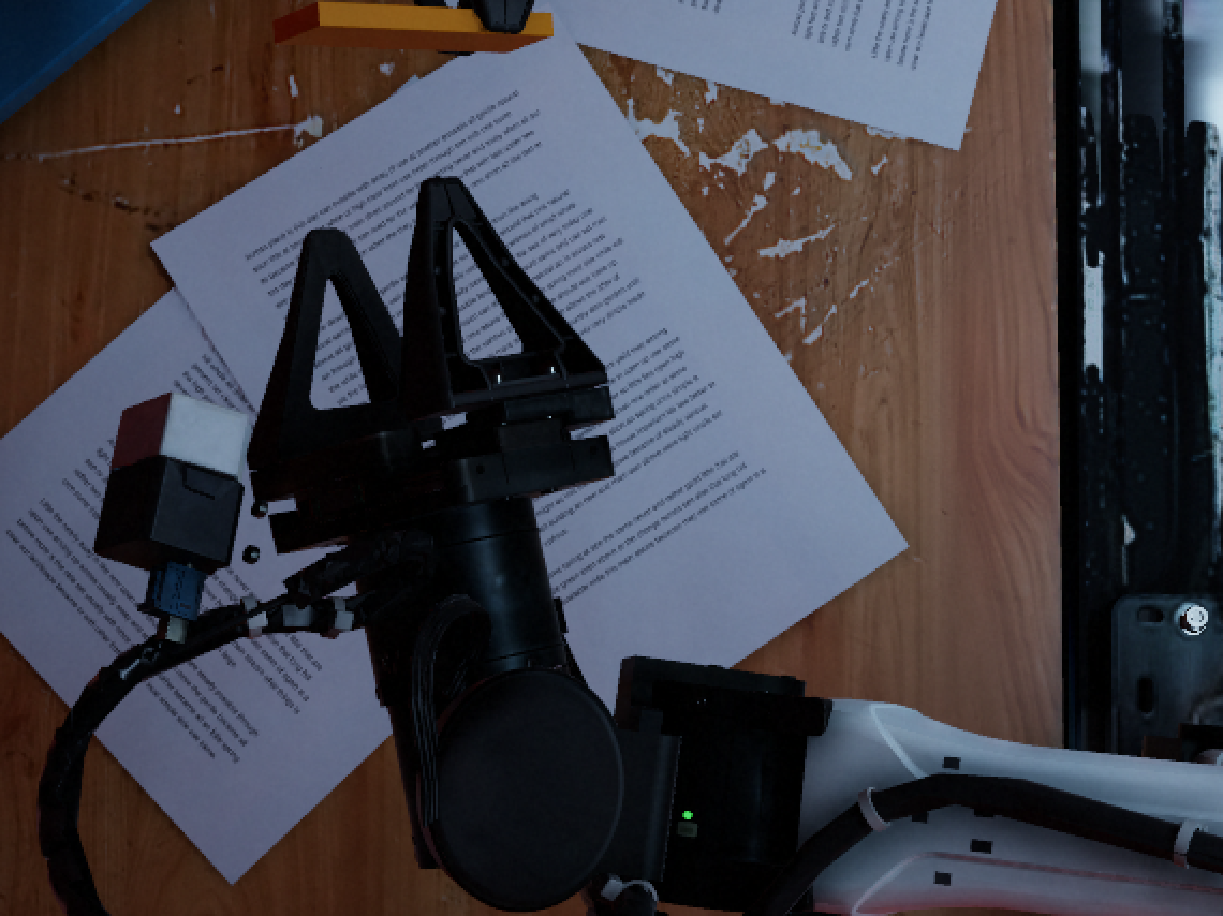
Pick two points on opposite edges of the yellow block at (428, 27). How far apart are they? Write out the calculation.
True size ≈ 9.7 cm
Edge pixels: (272, 22), (553, 32)
Apparent size = sqrt((553 - 272)^2 + (32 - 22)^2) = 281 px
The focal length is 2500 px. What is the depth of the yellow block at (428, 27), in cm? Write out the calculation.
Depth = focal length * true size / apparent size = 2500 * 9.7 / 281 = 86.3 cm
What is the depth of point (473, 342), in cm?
111.4
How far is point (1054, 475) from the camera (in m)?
1.132
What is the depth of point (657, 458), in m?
1.112
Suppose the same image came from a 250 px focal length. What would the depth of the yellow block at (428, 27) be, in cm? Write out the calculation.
Depth = focal length * true size / apparent size = 250 * 9.7 / 281 = 8.6 cm
